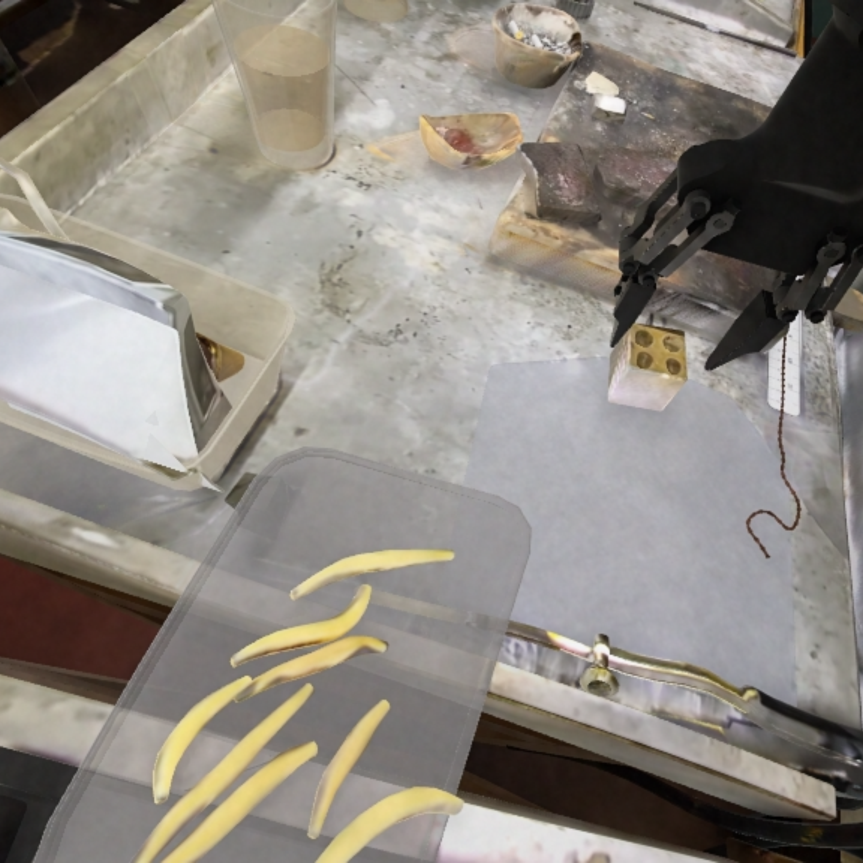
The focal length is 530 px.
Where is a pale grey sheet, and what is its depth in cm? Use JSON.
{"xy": [674, 468], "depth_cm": 33.5}
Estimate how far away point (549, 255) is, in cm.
38.0
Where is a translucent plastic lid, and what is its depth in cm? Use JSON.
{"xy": [116, 793], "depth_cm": 17.3}
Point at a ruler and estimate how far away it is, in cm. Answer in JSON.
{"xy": [790, 372], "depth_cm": 39.6}
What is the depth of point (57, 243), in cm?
22.7
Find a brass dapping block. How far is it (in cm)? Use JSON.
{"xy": [658, 357], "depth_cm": 33.0}
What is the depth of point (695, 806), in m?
0.408
